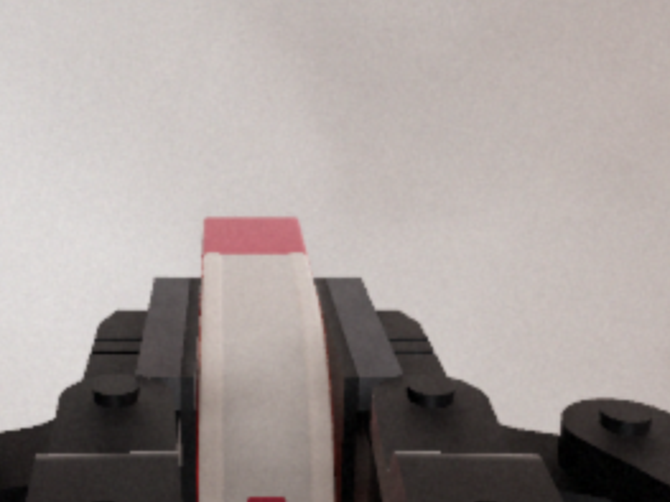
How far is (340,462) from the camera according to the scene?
0.420ft

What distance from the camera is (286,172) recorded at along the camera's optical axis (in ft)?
0.850

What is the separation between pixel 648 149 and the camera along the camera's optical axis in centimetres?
26.4

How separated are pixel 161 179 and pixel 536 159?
87 millimetres

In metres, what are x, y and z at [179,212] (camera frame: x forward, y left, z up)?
(0.260, 0.037, 0.009)

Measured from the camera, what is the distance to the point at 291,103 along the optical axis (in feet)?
0.835

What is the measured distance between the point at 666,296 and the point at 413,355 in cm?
15.1

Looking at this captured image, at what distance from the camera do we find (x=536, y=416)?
281mm

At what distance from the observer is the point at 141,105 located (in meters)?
0.252

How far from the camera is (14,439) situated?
0.114 meters

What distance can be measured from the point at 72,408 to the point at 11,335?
16.3 centimetres

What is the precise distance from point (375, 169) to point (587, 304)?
61 mm

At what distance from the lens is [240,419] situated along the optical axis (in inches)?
5.05

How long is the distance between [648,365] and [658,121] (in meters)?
0.060

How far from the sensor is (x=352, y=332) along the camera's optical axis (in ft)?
0.446

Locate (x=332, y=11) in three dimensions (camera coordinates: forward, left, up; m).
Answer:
(0.249, 0.001, 0.054)

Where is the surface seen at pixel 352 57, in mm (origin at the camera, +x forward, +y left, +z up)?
(253, -4, 44)
